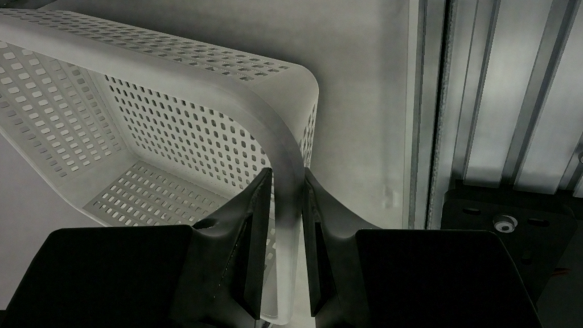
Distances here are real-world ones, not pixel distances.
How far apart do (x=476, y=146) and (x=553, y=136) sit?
37 mm

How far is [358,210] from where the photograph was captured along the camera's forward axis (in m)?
0.269

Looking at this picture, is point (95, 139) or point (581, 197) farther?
point (95, 139)

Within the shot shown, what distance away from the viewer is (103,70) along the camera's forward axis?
12.0cm

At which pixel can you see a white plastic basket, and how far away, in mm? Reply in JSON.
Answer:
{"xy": [292, 105], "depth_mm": 143}

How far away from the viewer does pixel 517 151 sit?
0.178m

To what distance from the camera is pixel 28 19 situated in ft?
0.676

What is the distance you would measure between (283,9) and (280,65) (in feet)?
0.125

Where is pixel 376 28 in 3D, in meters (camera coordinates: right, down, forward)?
(0.052, -0.083, 0.163)

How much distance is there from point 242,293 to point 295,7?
6.86 inches

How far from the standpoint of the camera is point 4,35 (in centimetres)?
14.1

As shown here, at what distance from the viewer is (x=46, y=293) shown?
3.3 centimetres

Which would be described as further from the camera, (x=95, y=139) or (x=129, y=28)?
(x=95, y=139)

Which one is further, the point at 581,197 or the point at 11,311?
the point at 581,197

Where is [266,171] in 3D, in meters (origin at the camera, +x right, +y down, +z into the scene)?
(-0.013, 0.004, 0.139)

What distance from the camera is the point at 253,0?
185 mm

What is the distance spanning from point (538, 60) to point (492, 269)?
172 mm

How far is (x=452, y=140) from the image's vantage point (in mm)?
184
